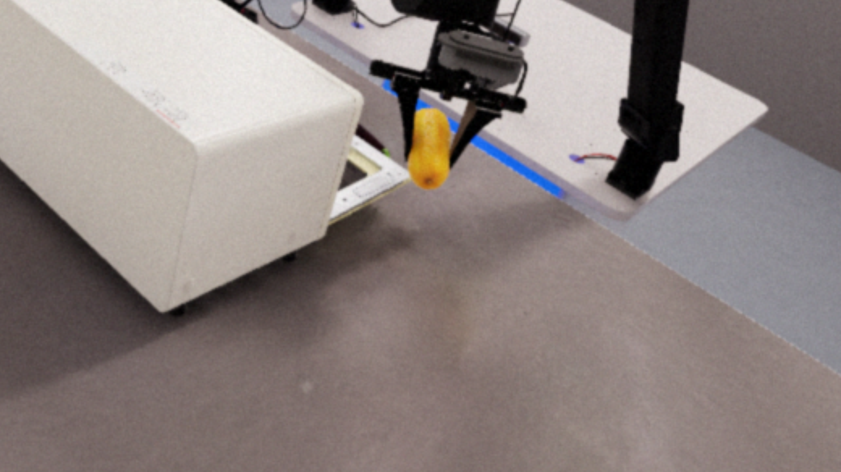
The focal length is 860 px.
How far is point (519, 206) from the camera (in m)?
1.130
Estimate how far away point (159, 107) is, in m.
0.703
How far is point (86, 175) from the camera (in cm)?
77.8
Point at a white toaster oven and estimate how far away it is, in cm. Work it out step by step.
Pixel: (46, 80)
Opposite edges: (55, 211), (243, 16)
Apparent span = √((243 − 55)² + (211 − 16)²) = 271 px
Real span ≈ 26.5 cm
Depth = focal length × real span ÷ apparent span = 860 × 26.5 ÷ 271 = 84.1 cm
